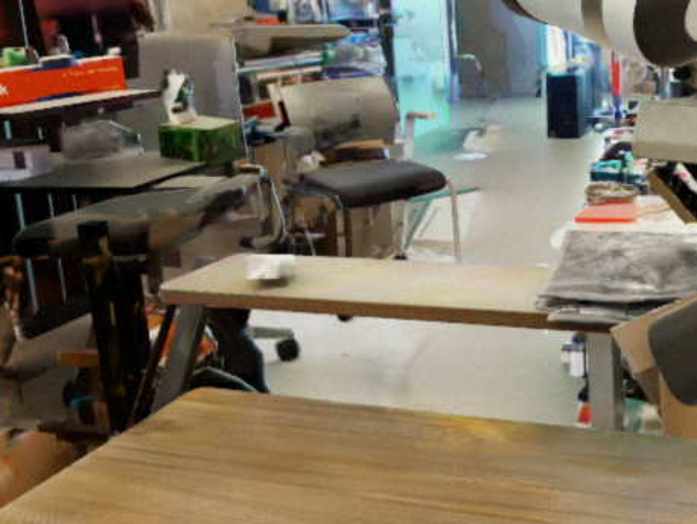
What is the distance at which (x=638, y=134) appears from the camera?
2.113ft

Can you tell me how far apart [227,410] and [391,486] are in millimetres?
260

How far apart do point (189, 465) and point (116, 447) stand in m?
0.10

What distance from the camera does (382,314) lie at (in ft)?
3.02

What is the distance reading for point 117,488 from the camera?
91.2 cm

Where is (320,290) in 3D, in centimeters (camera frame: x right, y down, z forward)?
(-2.5, 2.6, 97.8)

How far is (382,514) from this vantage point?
806 mm

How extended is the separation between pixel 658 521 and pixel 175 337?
591 millimetres

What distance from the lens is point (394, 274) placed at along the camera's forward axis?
100.7 centimetres

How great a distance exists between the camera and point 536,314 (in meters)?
0.84

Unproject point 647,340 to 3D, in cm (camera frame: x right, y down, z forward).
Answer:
(9.4, 2.5, 29.7)

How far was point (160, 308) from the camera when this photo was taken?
2.30 metres

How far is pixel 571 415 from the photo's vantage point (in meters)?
2.55

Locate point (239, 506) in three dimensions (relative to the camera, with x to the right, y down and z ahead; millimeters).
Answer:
(-86, 200, 851)

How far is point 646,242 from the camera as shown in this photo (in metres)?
0.87
